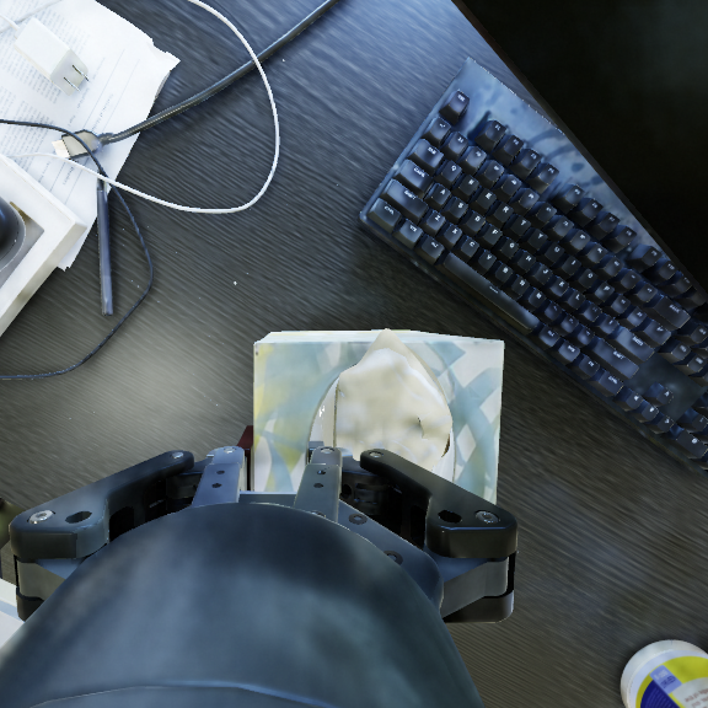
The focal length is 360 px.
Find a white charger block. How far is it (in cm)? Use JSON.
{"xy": [43, 46], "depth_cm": 29.6}
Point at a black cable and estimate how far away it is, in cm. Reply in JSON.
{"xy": [92, 138], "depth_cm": 32.1}
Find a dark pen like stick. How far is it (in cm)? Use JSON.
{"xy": [103, 237], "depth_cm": 33.4}
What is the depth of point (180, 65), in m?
0.33
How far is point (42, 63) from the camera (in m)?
0.30
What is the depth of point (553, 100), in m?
0.24
